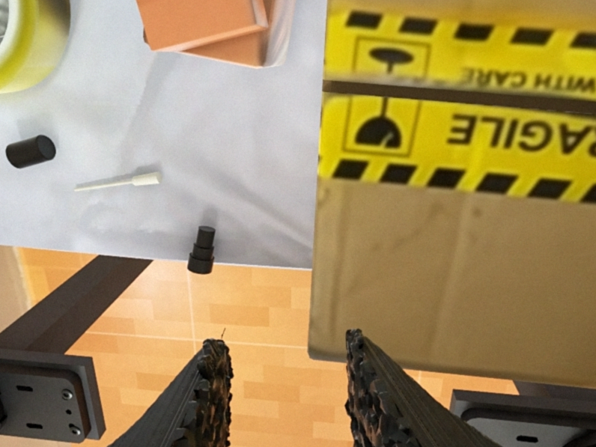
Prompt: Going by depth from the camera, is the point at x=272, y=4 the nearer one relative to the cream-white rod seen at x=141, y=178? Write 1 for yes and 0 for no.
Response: 1

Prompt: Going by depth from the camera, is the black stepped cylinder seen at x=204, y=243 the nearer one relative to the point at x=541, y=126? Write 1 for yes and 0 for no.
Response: 0

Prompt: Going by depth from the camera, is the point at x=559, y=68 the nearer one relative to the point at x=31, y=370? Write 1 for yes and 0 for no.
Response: 1

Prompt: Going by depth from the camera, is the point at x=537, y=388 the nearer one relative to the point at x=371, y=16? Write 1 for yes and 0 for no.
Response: 0

